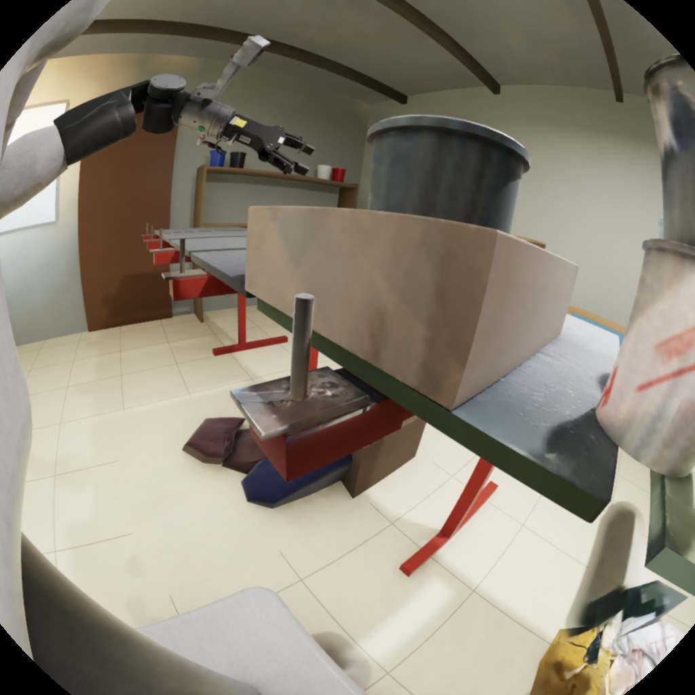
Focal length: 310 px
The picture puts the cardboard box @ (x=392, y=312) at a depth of 7.9in.
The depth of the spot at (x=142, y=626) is 13.4in.
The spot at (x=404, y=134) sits 9.5in from the camera.
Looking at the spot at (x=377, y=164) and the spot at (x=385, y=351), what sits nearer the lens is the spot at (x=385, y=351).
